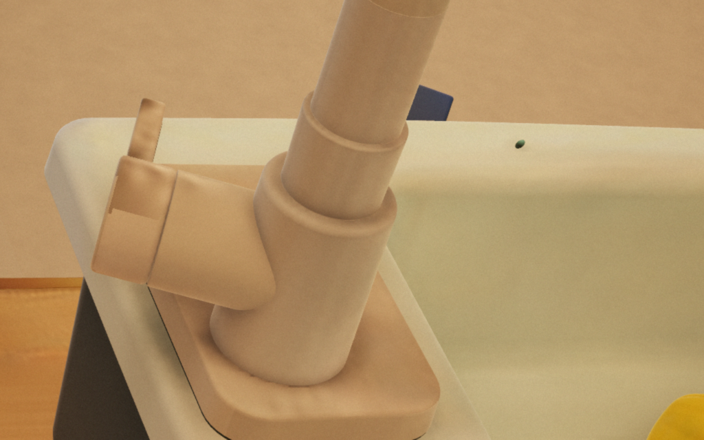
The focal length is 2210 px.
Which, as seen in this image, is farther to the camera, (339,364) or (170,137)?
(170,137)

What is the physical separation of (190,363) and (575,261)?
0.156 meters

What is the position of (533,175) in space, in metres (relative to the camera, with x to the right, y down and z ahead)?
(0.046, -0.011, 0.564)

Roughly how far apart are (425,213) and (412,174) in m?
0.012

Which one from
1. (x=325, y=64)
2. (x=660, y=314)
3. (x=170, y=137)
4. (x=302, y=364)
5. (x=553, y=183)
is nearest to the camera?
(x=325, y=64)

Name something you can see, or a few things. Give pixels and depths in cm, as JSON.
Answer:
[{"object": "toy faucet spout", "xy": [320, 195], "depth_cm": 43.2}]

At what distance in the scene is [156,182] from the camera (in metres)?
0.441

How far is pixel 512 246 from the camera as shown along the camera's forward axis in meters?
0.571

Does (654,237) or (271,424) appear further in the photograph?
(654,237)

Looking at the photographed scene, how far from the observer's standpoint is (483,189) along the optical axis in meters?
0.557

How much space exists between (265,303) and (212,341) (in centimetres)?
2.1

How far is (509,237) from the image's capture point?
1.866 ft

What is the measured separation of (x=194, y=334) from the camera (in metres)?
0.459

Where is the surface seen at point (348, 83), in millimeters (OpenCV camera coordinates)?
(-1, -26, 419)

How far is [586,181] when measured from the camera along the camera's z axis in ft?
1.870

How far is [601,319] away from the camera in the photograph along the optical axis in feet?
1.964

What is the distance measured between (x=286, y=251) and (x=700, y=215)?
0.187 meters

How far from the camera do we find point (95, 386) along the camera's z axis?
1.673ft
